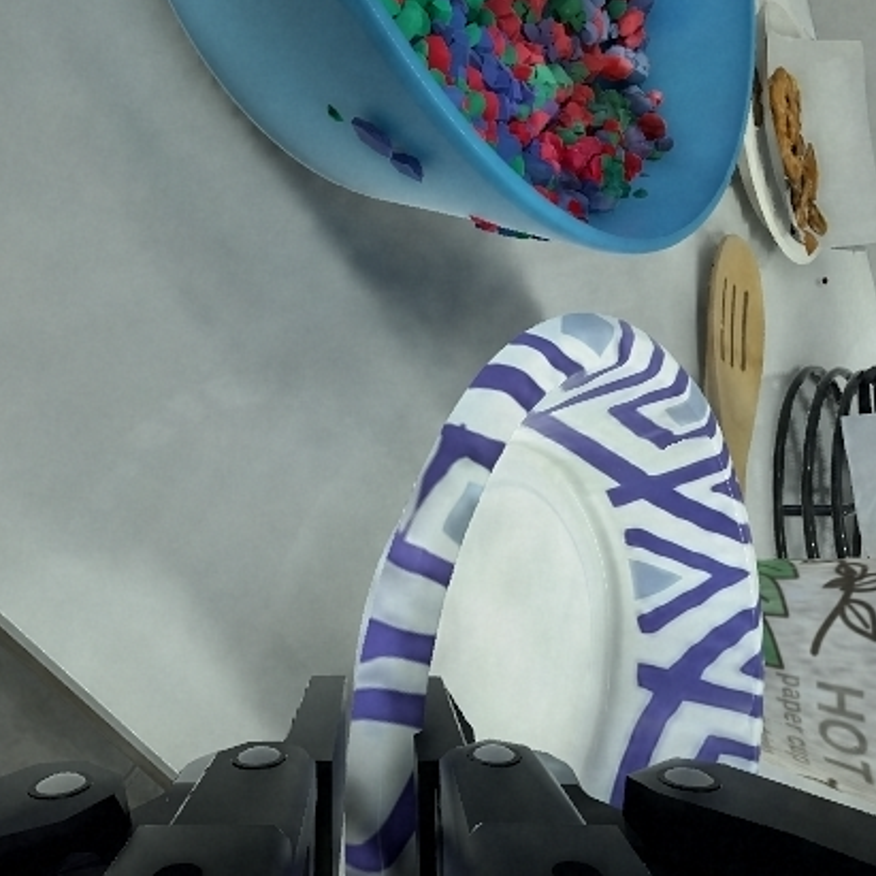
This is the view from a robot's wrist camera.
What's the offset between my fingertips and the napkin located at (840, 207), per axis of my own frame? No need to be exact. Use a full sentence.
Measured from the fingertips in the gripper frame, the napkin located at (840, 207) lies 27 cm to the right, 21 cm up and 26 cm forward.

